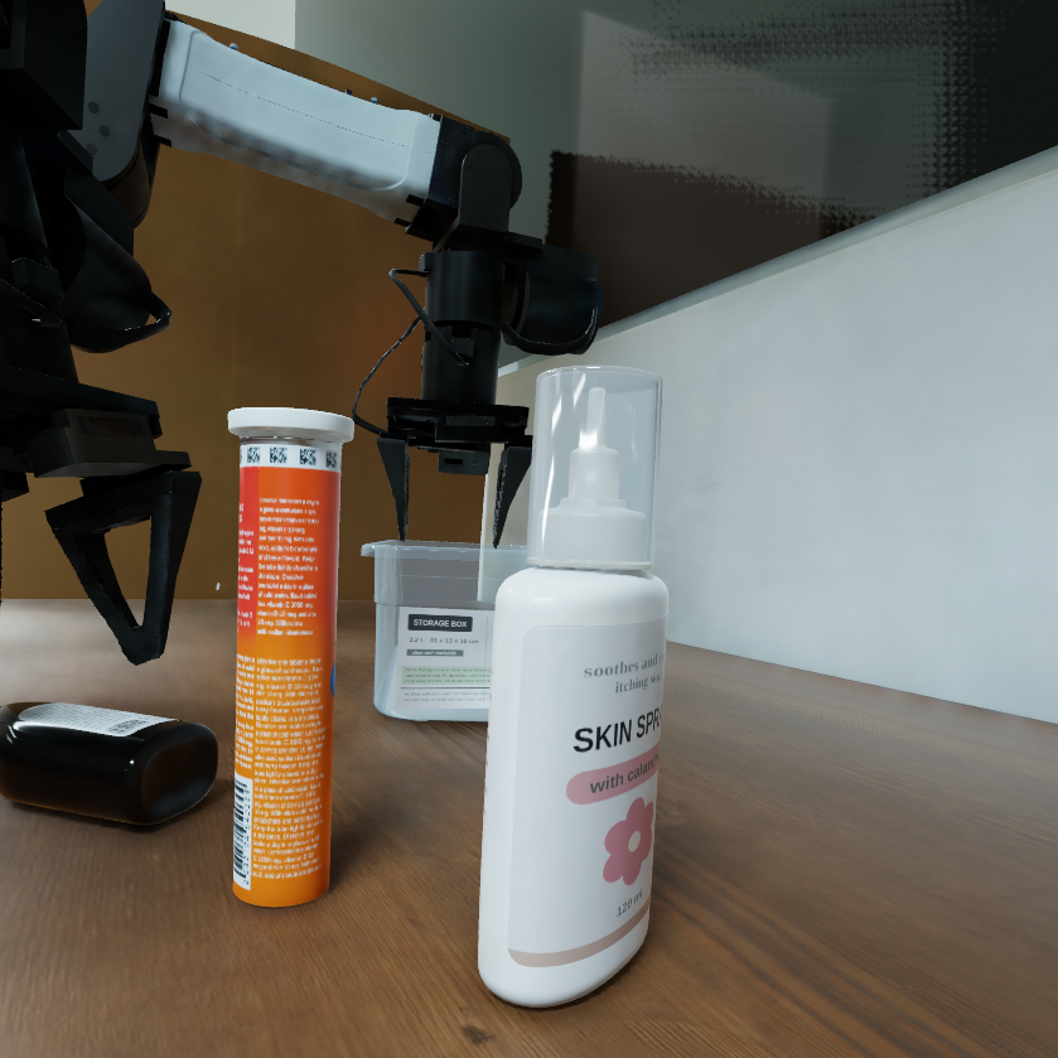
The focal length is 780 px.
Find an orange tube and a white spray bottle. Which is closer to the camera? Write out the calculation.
Orange tube: at (273, 619), depth ≈ 20.8 cm
White spray bottle: at (549, 797), depth ≈ 16.8 cm
Comparison: 16.8 < 20.8
Answer: white spray bottle
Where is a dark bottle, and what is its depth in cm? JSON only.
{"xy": [121, 774], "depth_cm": 25.6}
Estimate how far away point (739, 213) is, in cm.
81.1
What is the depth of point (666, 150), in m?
0.92
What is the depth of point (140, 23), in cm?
45.7
